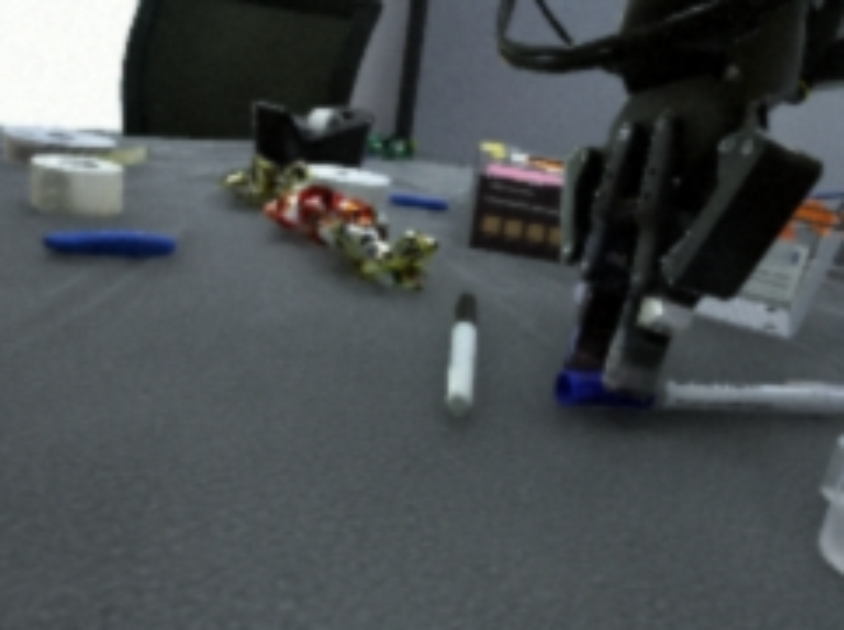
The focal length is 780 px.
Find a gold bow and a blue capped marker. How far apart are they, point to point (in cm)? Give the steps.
Gold bow: at (422, 246), depth ≈ 46.4 cm
Blue capped marker: at (838, 407), depth ≈ 36.9 cm
Offset across the image ≈ 21.6 cm
Depth offset = 46.4 − 36.9 = 9.5 cm
Distance = √(offset across the image² + depth offset²) = √(21.6² + 9.5²) = 23.6 cm
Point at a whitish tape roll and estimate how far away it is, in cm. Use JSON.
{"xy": [61, 183], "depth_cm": 47.3}
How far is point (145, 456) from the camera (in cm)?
23.6
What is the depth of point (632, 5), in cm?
30.6
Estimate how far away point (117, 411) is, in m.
0.26
